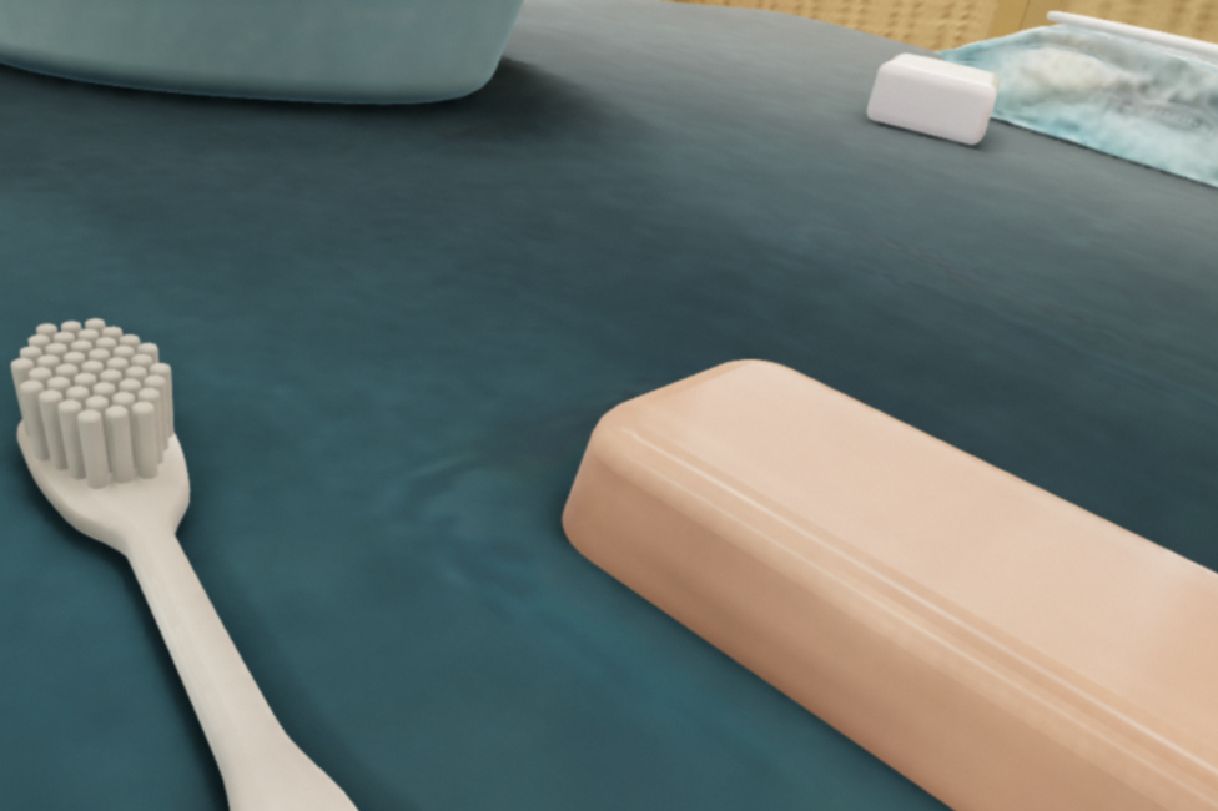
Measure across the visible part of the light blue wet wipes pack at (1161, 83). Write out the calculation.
Physical span ≈ 6.5 cm
Endpoints: (1143, 164), (1172, 35)
Span in the image = √((1172 − 1143)² + (164 − 35)²) = 132 px
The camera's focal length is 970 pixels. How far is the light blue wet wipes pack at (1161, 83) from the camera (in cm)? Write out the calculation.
Distance = focal length × physical span ÷ span in the image = 970 × 6.5 ÷ 132 = 47.8 cm
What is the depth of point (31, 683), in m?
0.09
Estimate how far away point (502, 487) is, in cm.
12.9
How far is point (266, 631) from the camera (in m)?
0.10
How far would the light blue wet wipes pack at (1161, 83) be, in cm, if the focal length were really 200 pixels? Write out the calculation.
Distance = focal length × physical span ÷ span in the image = 200 × 6.5 ÷ 132 = 9.8 cm
